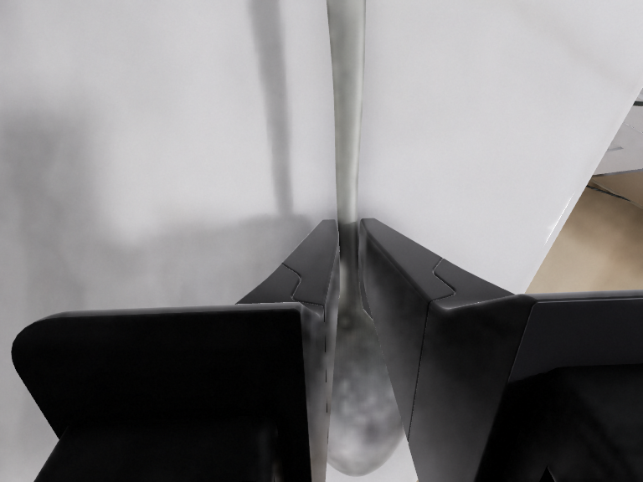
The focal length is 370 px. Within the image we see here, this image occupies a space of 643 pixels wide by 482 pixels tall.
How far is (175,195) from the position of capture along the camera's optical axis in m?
0.132

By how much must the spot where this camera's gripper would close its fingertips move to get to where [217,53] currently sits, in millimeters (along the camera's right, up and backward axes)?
(-43, 63, -18)

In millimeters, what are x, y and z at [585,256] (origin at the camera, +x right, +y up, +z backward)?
(769, -45, -1080)

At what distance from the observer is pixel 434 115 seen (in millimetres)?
130

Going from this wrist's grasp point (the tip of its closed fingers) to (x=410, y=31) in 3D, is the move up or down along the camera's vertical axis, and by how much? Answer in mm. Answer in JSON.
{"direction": "up", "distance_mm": 71}

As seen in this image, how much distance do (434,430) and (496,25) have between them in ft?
0.430

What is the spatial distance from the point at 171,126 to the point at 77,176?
3.8cm

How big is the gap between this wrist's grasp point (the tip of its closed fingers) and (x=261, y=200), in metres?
0.038

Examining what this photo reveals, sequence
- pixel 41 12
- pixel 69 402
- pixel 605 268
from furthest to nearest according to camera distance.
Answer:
pixel 605 268 > pixel 41 12 > pixel 69 402

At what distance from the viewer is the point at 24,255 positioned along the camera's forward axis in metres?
0.133

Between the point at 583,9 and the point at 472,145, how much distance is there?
0.192 ft

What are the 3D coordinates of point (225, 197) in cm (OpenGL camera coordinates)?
(-3.4, 1.5, -13.2)

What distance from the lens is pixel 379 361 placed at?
10.8 centimetres

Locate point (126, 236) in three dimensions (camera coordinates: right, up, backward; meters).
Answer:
(-0.070, 0.002, -0.133)

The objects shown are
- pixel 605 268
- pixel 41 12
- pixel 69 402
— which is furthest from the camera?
pixel 605 268

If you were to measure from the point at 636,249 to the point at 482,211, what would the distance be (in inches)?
50.33

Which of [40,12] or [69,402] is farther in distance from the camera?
[40,12]

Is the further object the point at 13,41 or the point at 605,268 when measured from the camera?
the point at 605,268

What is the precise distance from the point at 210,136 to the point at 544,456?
12.5 cm

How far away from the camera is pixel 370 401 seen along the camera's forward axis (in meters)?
0.109

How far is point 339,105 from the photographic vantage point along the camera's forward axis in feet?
0.329

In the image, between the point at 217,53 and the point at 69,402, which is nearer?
the point at 69,402

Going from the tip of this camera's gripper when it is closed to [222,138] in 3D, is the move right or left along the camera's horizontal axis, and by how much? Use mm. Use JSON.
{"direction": "left", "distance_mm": 42}

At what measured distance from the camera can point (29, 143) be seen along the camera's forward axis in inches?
5.13

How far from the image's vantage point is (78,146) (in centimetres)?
13.0

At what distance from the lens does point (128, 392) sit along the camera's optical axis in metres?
0.039

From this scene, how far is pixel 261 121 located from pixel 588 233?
4.053ft
